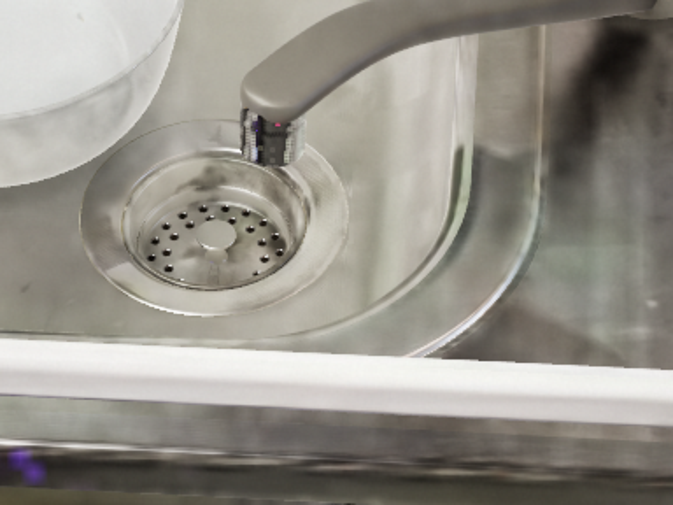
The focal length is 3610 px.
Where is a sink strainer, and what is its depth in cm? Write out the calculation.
Pixel: (262, 218)
Endpoints: (122, 223), (304, 223)
Apparent span = 304 − 122 = 182 px
True span ≈ 8.1 cm
Depth = focal length × true span / apparent span = 3610 × 8.1 / 182 = 160.7 cm
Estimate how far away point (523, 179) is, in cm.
139.7
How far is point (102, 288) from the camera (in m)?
1.568
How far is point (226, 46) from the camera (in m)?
1.666
